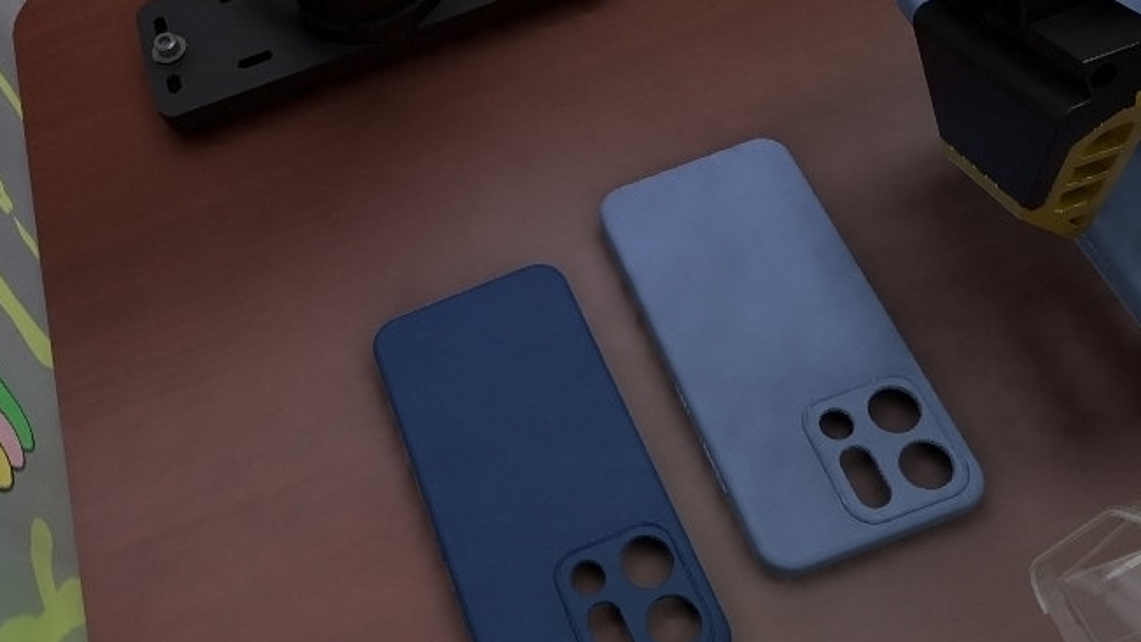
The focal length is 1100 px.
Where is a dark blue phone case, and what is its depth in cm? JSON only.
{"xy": [541, 471], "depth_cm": 35.4}
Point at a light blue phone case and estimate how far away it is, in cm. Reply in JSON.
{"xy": [756, 293], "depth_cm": 37.2}
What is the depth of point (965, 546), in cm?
33.2
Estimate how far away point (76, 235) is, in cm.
44.6
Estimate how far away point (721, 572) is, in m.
0.34
